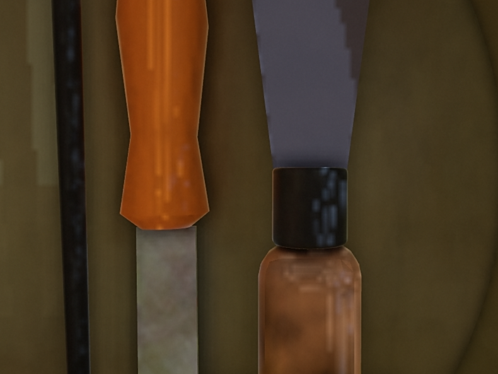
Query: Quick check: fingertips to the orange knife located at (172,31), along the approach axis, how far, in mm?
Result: 37 mm
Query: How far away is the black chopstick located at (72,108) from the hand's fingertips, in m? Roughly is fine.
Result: 0.08 m
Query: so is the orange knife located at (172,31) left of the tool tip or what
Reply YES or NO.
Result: YES
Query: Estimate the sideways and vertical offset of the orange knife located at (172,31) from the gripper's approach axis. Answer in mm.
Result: 33 mm left and 75 mm up
